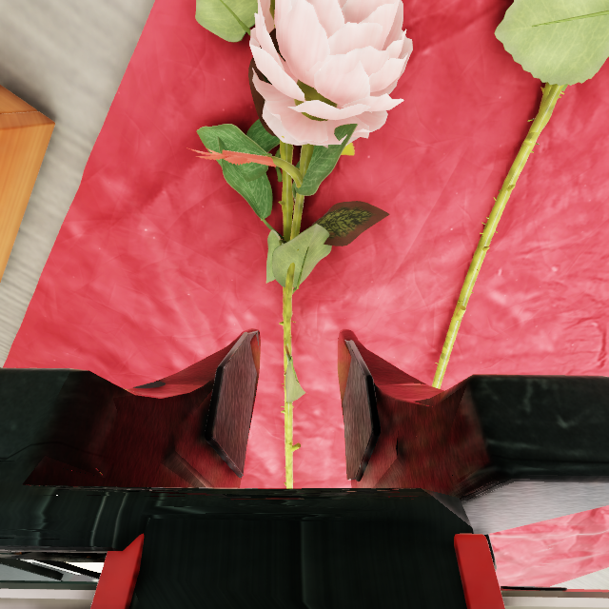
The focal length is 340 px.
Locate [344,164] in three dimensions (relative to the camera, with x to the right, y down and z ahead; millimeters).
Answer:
(16, -57, 138)

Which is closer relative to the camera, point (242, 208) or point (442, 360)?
point (242, 208)

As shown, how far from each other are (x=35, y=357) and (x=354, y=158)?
20.5cm

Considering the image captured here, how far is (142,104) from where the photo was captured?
0.128m

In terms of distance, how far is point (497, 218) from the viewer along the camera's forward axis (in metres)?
0.145

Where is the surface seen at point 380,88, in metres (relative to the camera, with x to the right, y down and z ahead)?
(0.022, -0.063, 0.098)

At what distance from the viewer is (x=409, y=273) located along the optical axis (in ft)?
0.540

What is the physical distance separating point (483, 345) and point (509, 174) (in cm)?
9.2

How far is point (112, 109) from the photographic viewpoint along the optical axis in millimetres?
129

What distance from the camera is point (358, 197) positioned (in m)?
0.146

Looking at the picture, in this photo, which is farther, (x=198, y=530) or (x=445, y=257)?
(x=445, y=257)

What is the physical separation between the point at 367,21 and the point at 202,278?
4.79 inches

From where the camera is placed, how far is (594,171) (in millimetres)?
139

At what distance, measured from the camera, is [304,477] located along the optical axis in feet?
0.841

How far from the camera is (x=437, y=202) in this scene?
0.479 ft

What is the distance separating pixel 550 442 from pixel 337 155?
9.2cm

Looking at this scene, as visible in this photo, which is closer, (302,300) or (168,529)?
(168,529)
